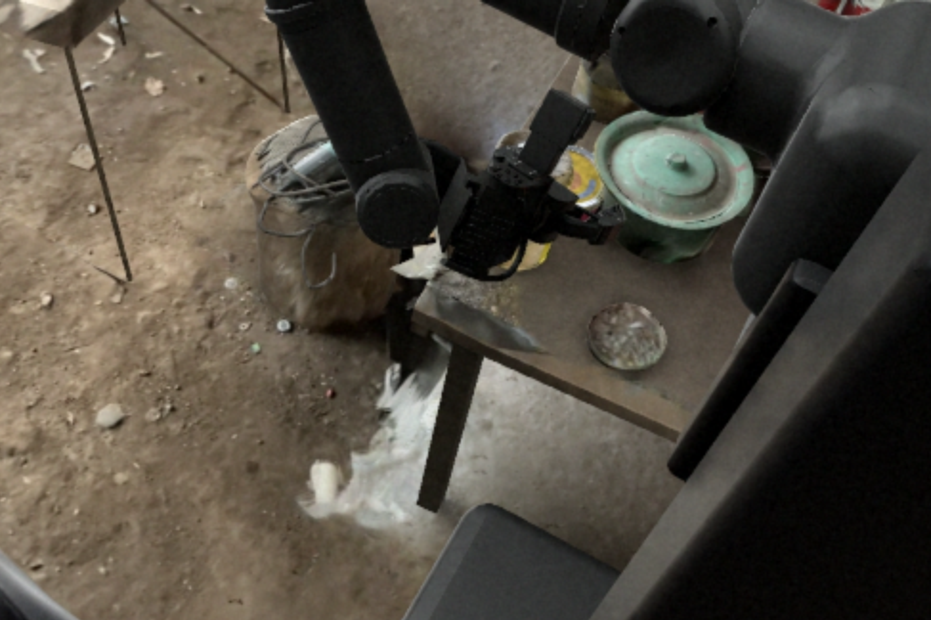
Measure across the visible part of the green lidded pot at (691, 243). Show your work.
Real span ≈ 20.0 cm
Opposite edges: (604, 187), (753, 187)
Apparent span = 753 − 604 = 149 px
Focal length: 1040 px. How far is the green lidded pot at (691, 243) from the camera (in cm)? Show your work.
Depth = focal length × real span ÷ apparent span = 1040 × 20.0 ÷ 149 = 139.6 cm
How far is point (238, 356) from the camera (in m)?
2.042
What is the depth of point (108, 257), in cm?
214.6
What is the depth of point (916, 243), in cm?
41.4
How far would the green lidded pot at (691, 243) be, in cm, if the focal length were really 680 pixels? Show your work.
Depth = focal length × real span ÷ apparent span = 680 × 20.0 ÷ 149 = 91.3 cm
